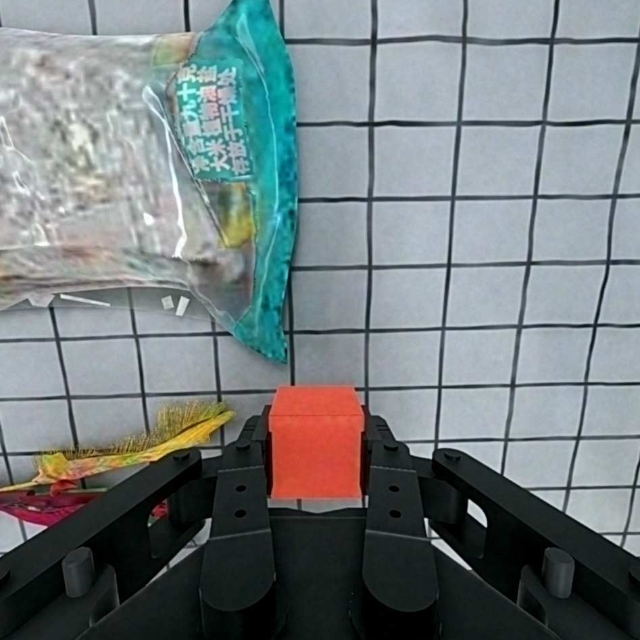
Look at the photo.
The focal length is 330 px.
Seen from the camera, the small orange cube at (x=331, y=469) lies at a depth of 4.9 inches.
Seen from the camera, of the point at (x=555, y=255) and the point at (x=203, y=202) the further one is the point at (x=555, y=255).
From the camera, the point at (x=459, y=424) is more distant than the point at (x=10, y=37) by 2.6 inches.
